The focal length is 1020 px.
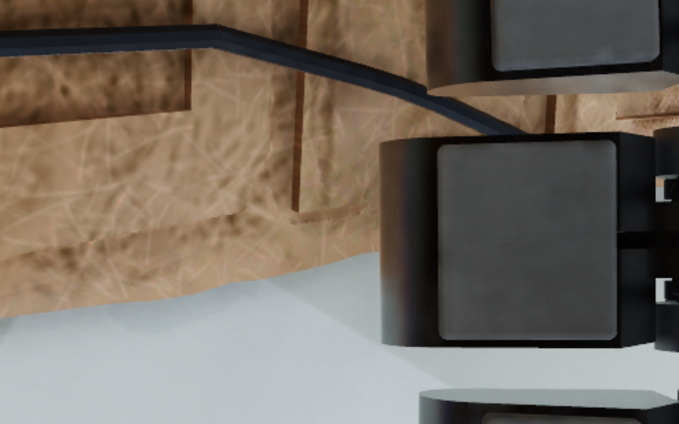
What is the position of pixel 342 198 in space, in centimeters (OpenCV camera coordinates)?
(0.0, -0.2, 17.7)

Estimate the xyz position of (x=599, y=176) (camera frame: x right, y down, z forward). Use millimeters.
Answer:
(34, -4, 135)

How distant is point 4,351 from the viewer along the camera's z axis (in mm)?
159

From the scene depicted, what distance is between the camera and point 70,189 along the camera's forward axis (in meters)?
0.150

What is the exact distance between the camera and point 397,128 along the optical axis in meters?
0.180

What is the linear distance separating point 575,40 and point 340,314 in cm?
7.8

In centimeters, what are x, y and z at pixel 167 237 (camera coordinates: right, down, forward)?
(-2.8, 0.4, 16.3)

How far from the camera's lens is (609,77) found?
0.459 ft

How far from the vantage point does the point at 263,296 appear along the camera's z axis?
0.183 meters

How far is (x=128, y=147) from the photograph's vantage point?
0.153m

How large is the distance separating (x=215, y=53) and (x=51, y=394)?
6.2 centimetres

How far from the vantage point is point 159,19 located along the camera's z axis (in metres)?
0.154

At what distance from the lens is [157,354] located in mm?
174

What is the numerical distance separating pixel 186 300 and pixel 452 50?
6.6 cm

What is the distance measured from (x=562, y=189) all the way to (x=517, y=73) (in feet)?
0.054

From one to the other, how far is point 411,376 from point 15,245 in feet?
0.299

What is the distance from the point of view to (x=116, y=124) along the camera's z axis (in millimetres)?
151

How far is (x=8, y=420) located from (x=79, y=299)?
0.081ft
